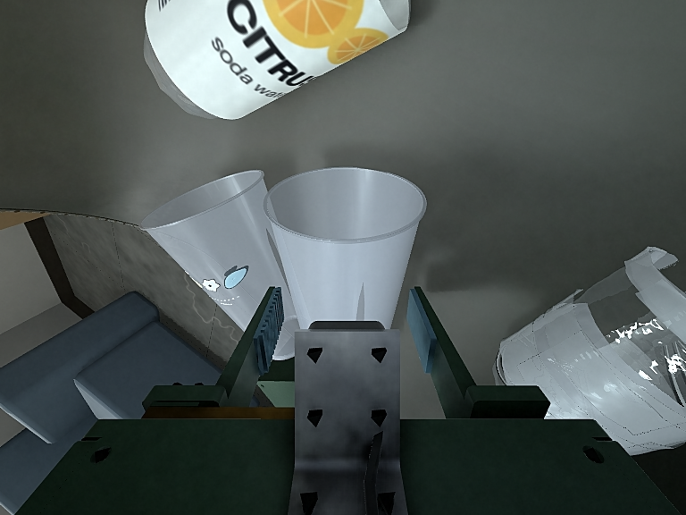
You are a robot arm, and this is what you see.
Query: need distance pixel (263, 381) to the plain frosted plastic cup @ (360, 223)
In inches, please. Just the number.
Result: 29.8
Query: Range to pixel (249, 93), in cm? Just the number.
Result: 13.2
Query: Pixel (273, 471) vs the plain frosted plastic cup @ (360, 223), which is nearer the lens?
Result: pixel (273, 471)
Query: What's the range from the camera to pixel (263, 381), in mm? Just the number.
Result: 803
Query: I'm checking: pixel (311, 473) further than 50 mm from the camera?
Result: yep
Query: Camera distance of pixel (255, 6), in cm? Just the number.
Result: 9.9
